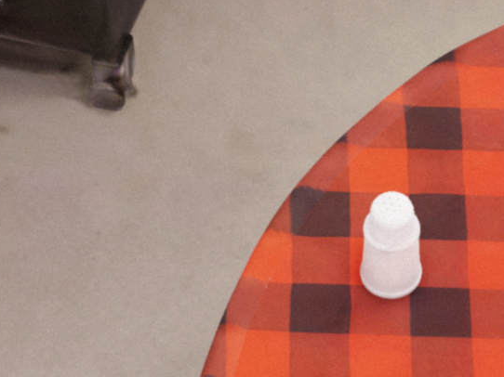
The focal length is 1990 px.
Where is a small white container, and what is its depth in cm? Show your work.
Position in the image: (383, 264)
Edges: (363, 245), (419, 245)
Span in pixels = 419 - 363 = 56 px
Actual span ≈ 3.7 cm
Distance from the camera = focal length · actual span / span in pixels = 1990 · 3.7 / 56 = 131.5 cm
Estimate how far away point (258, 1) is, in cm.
257.2
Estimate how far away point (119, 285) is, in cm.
228.9
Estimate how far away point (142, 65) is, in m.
2.512
